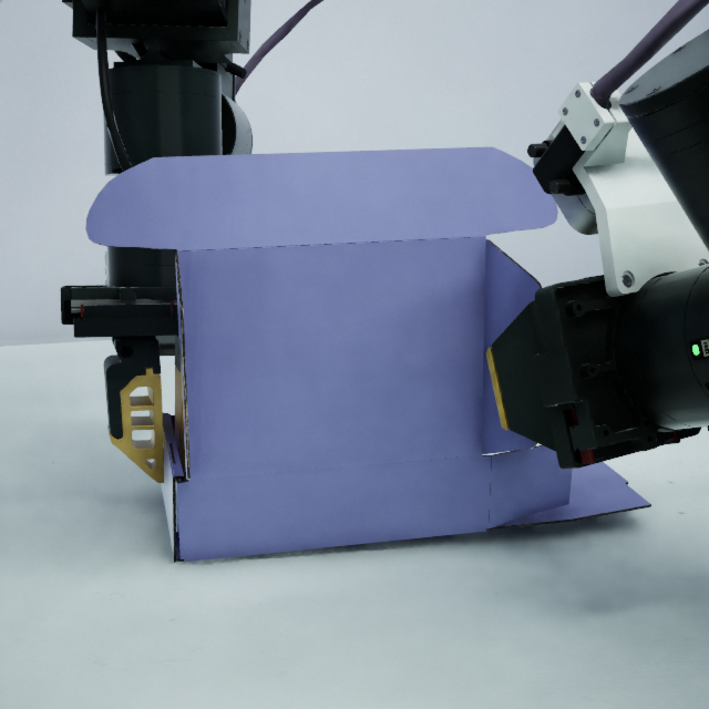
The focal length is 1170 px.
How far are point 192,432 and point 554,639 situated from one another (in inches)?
6.93

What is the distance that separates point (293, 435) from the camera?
0.52 metres

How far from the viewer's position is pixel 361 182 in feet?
1.66

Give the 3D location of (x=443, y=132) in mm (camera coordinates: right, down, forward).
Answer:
(80, -200, 1054)

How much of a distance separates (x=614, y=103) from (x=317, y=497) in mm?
222

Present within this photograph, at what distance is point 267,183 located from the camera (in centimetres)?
49.8

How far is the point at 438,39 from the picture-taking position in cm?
103.2

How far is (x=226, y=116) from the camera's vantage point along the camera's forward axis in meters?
0.61

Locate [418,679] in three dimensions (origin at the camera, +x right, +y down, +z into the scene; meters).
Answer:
(0.024, 0.120, 0.432)

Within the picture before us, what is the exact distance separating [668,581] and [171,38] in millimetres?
340

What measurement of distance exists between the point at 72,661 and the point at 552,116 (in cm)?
79.0

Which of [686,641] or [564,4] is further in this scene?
[564,4]

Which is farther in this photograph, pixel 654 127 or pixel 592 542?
pixel 592 542

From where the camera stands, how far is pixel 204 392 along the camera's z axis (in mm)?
506

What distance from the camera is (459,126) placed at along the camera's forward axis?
1.06m

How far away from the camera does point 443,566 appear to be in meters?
0.53

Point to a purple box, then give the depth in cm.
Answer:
(402, 278), 51.2 cm

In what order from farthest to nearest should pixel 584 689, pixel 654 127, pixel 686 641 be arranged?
pixel 686 641
pixel 584 689
pixel 654 127
